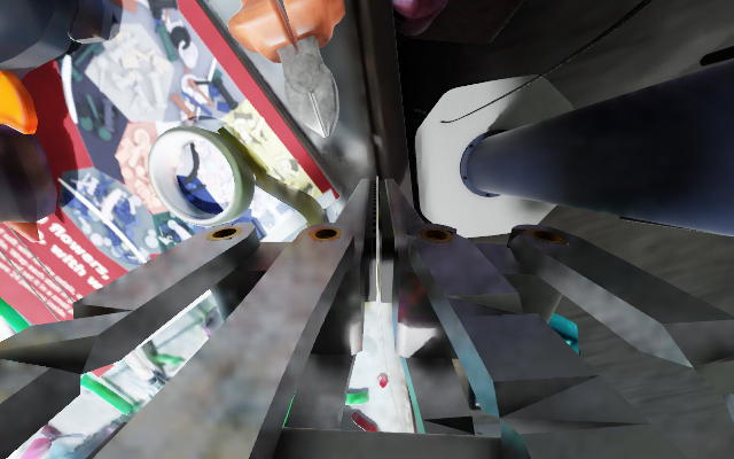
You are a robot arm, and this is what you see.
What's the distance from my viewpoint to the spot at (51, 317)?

roughly 15.5 cm

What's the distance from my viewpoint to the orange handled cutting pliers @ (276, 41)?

roughly 9.6 cm

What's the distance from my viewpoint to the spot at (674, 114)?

roughly 21.5 cm

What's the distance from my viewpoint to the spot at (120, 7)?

roughly 10.3 cm

